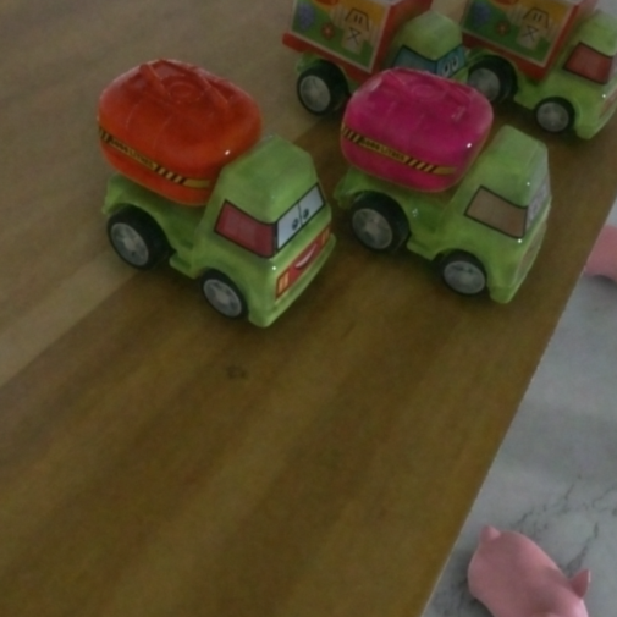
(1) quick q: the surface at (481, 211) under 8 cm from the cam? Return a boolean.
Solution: False
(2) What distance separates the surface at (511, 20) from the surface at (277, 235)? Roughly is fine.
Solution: 11 cm.
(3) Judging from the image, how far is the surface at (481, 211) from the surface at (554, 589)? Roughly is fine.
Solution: 18 cm.
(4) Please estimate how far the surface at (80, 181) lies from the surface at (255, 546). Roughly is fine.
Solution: 9 cm.
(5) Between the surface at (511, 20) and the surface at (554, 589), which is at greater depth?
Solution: The surface at (554, 589).
